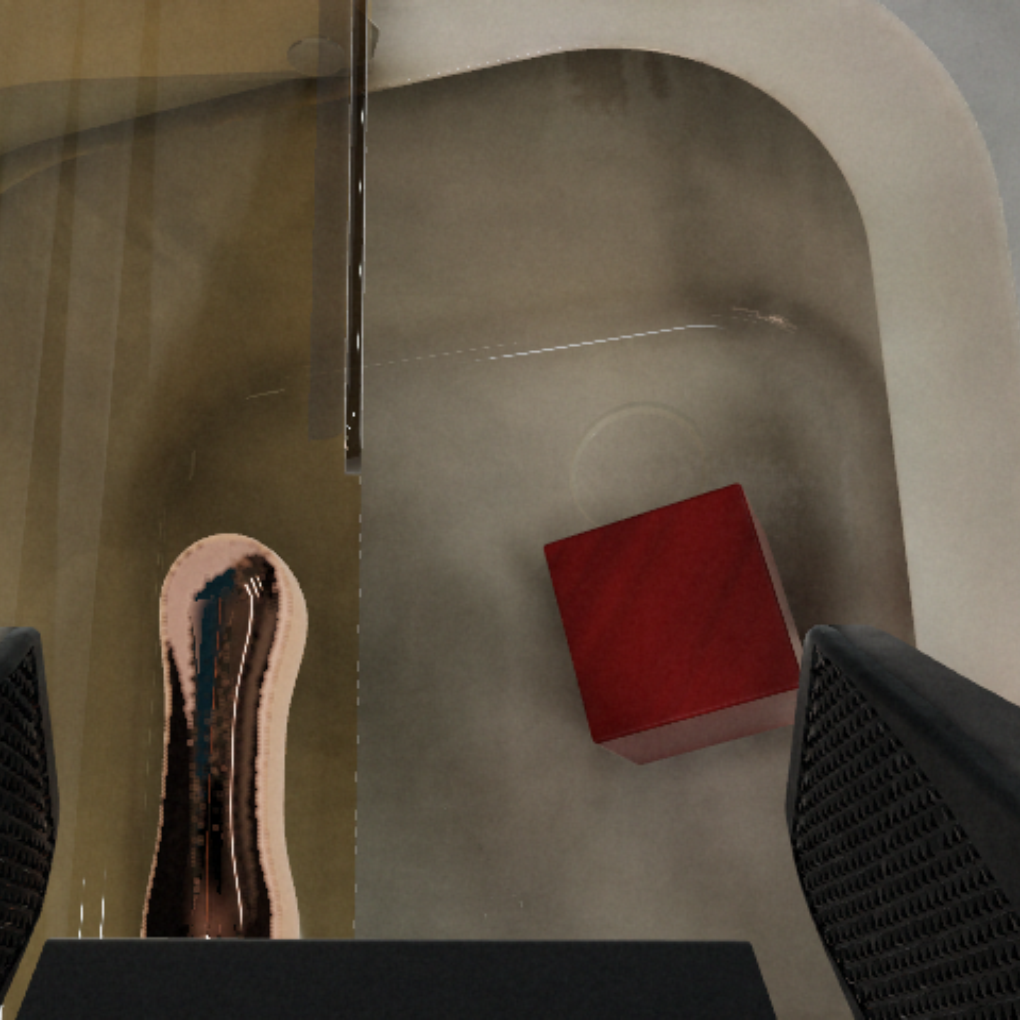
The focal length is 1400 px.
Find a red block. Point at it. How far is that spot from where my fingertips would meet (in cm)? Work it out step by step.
Where the fingertips would meet: at (420, 715), depth ≈ 13.0 cm
Red block: at (664, 606), depth ≈ 32.1 cm
Ahead = object depth − fingertip depth = 32.1 − 13.0 = 19.1 cm
Right of the fingertips ≈ 5.6 cm
Down from the fingertips ≈ 0.3 cm
Distance = √(ahead² + right² + down²) = √(19.1² + 5.6² + 0.3²) = 19.9 cm
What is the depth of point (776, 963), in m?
0.338
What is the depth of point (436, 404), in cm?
41.2
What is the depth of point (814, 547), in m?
0.362
